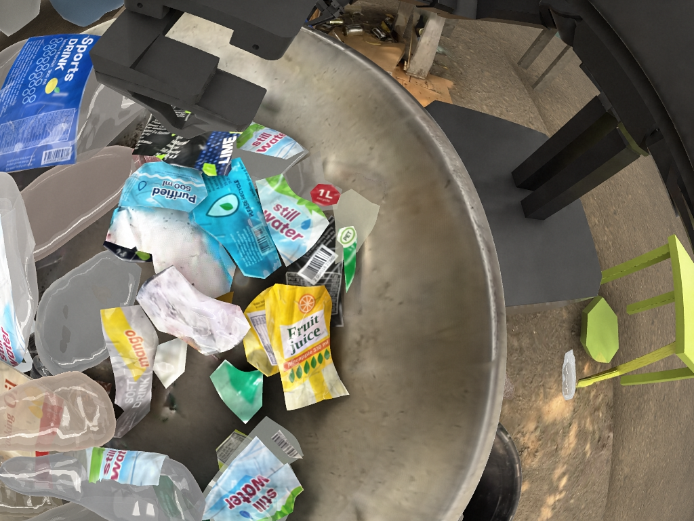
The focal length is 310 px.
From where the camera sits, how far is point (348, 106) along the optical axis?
21.4 centimetres

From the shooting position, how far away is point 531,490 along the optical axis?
71.1cm

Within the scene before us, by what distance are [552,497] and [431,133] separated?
131.4cm

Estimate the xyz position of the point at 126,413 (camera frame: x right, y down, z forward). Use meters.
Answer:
(-0.184, 0.128, 0.187)

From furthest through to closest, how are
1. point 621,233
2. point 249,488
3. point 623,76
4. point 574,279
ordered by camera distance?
point 621,233
point 574,279
point 623,76
point 249,488

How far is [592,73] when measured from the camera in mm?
347

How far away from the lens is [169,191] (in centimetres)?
21.2

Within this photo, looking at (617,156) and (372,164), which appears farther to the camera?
(617,156)

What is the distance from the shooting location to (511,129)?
0.841 metres

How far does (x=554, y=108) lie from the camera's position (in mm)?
1474

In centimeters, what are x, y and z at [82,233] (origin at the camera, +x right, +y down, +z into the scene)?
(-27.8, -2.8, 23.6)

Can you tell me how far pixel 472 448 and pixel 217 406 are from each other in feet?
0.658

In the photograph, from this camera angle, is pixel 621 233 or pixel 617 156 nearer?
pixel 617 156

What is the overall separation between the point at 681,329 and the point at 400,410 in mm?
1074

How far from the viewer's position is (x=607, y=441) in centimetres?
82.5

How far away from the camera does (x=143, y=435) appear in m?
0.198

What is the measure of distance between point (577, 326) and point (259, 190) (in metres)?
1.252
